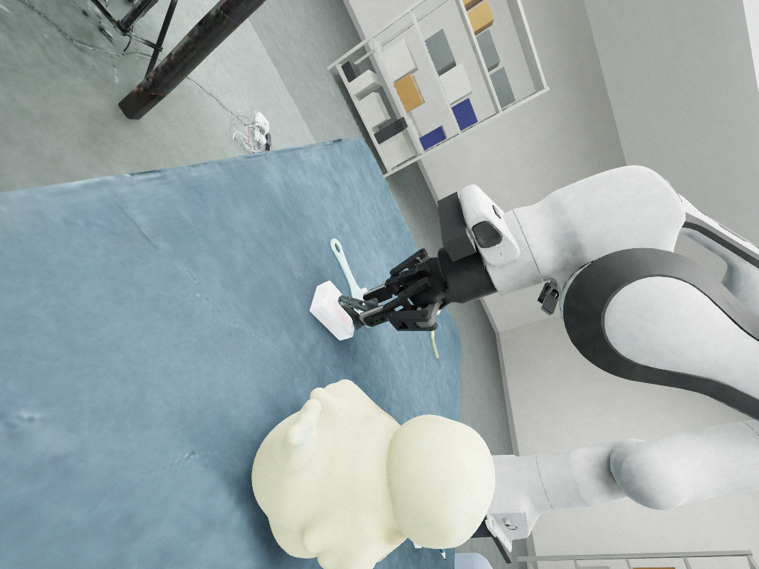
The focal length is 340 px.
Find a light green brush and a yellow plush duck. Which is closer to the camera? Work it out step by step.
Light green brush: at (353, 285), depth: about 58.4 cm
Yellow plush duck: at (370, 494), depth: about 24.8 cm
Comparison: 24.8 < 58.4
Answer: yellow plush duck
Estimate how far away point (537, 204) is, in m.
0.36
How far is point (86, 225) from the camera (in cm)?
25.2
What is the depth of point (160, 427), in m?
0.25
